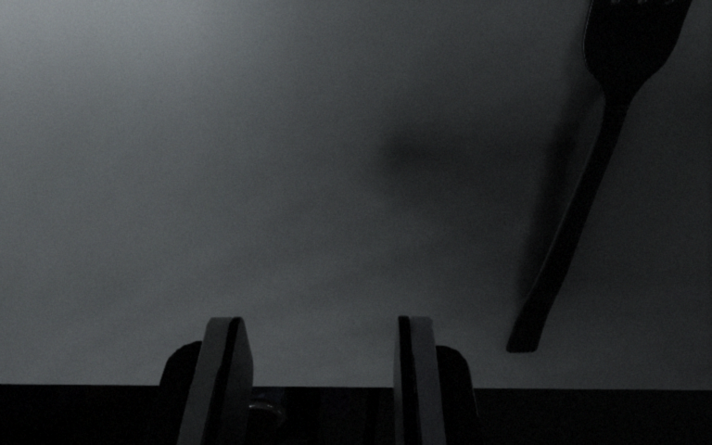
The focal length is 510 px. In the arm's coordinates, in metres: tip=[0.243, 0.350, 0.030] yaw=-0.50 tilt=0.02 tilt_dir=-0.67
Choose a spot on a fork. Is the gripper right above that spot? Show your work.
Fork: pixel (633, 31)
Where the gripper would land: (328, 164)
Gap right in the image: about 0.081 m
Gap up in the image: about 0.042 m
Image right, in the arm's axes = (cos(yaw), sin(yaw)) = (cos(-0.50), sin(-0.50)) = (0.878, -0.479)
Image up, in the arm's axes = (-sin(yaw), cos(yaw)) = (0.479, 0.878)
Move = gap right * image right + gap up * image up = 0.081 * (0.878, -0.479) + 0.042 * (0.479, 0.878) = (0.091, -0.002) m
Goal = tip + move = (0.243, 0.350) + (0.091, -0.002) = (0.334, 0.348) m
Distance to move = sqrt(0.091^2 + (-0.002)^2) = 0.091 m
Lined up (within 0.02 m)? 0.091 >= 0.02, so no
